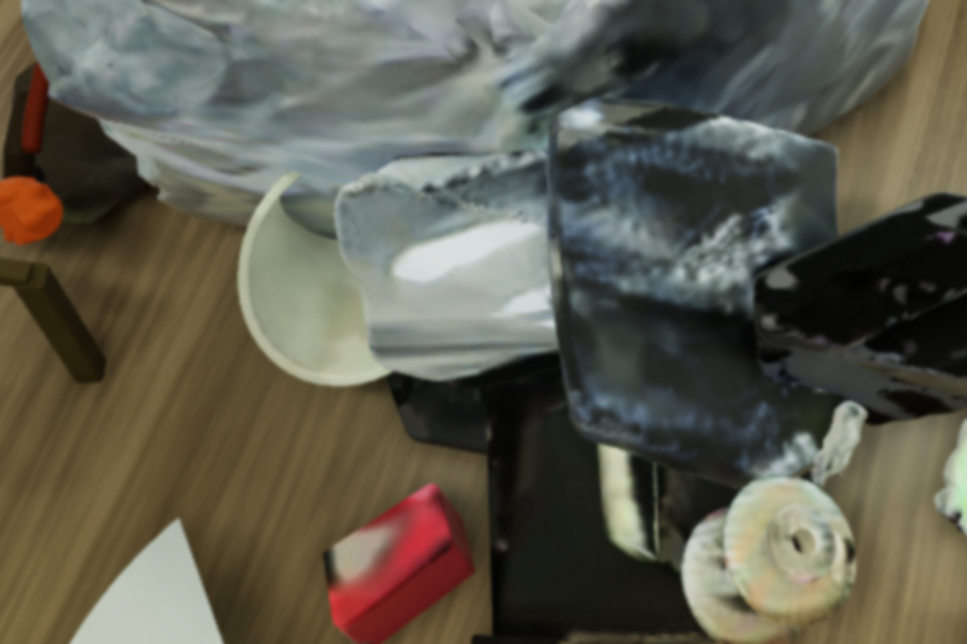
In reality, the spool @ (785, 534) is 6.6 centimetres wide.
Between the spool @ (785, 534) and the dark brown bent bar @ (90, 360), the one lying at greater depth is the dark brown bent bar.
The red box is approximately 4.0 centimetres in width.
